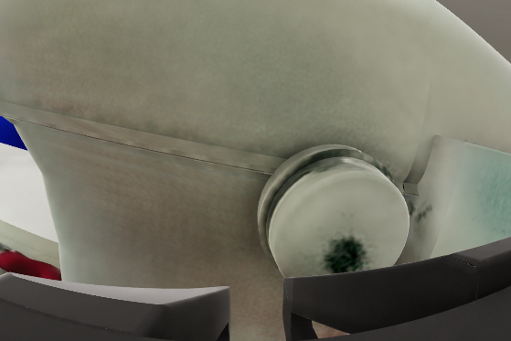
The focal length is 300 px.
Relative to where the hand is now, is the surface at (209,197) left or right? To center on the surface at (209,197), the arm must translate left.
Relative to where the hand is now, is the thread snips at (33,266) left or right? Compared with the jaws, the thread snips at (33,266) is off to the left.
depth from camera for the thread snips at (33,266) The range from the camera to the thread snips at (33,266) is 19.6 cm.
What lateral and vertical jog brings the TCP onto the line toward the surface at (56,136)? The in-plane displacement between the gripper axis and the surface at (56,136) amounts to 7.9 cm left and 5.4 cm up.
What horizontal-and-vertical displacement aligns the gripper with the surface at (4,74)? The end effector points straight at the surface at (4,74) after shifting 10.5 cm left and 7.9 cm up.
Distance from the jaw tips to the surface at (209,197) along the approach axis? Only counting the approach direction, the surface at (209,197) is forward of the fingertip plane by 2.3 cm.
